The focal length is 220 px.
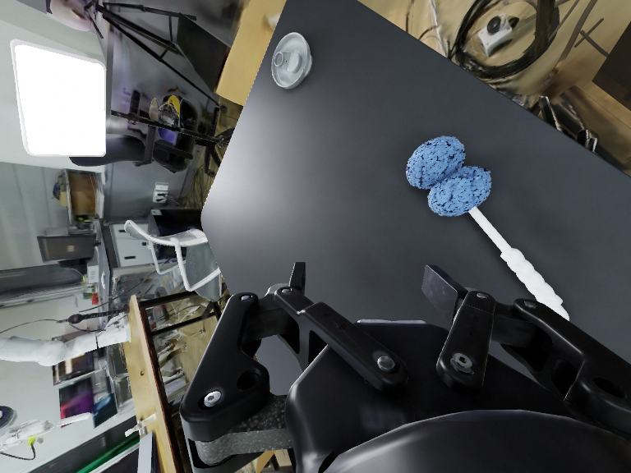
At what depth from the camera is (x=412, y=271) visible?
303 millimetres

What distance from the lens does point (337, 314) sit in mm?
88

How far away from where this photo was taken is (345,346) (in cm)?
7.2

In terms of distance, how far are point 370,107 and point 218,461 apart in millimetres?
385

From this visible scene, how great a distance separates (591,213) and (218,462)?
0.320 metres

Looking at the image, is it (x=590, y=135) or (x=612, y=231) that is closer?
(x=612, y=231)

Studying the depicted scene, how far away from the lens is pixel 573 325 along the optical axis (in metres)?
0.090

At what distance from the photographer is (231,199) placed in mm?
608

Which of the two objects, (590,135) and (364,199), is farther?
(590,135)

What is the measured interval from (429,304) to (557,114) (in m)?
0.810

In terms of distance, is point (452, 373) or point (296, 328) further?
point (296, 328)

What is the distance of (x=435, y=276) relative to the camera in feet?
0.457

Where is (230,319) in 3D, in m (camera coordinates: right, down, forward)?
(-0.035, 0.034, 0.091)

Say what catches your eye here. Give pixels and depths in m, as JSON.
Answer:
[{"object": "flask lid", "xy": [286, 69], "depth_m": 0.415}, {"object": "brush", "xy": [465, 190], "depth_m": 0.212}]

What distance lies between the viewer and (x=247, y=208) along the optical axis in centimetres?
55.8

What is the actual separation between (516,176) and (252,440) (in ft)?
1.005

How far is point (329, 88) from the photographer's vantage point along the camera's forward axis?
1.218ft

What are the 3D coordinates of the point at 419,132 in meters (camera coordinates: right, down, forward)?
(0.136, -0.136, 0.285)
